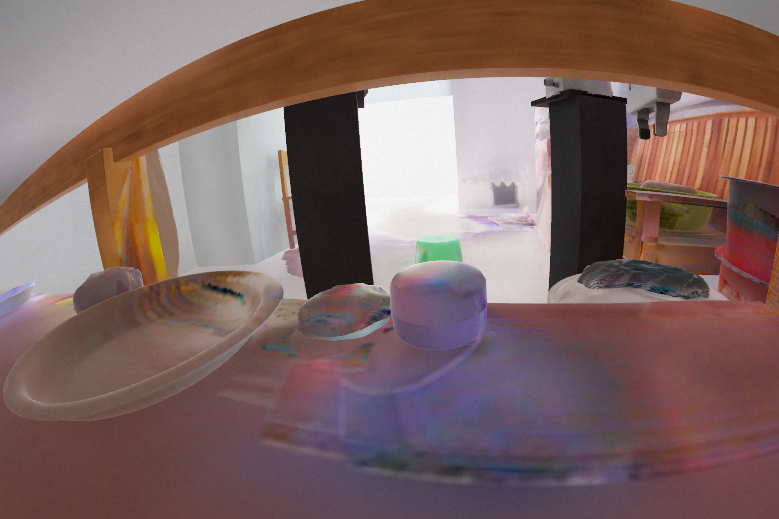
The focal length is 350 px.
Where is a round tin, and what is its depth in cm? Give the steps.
Pixel: (428, 316)
Edges: (390, 305), (486, 305)
Apparent size = 486 − 390 = 96 px
Actual size ≈ 6.0 cm
Distance = focal length × actual size ÷ apparent size = 350 × 6.0 ÷ 96 = 21.9 cm
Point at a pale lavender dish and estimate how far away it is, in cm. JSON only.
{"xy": [22, 294], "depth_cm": 39.5}
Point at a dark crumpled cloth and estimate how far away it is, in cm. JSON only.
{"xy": [632, 278], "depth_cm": 46.6}
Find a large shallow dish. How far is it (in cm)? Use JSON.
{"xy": [175, 341], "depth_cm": 24.0}
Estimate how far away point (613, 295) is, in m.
0.466
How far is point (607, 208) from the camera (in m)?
0.739
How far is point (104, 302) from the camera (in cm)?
26.0
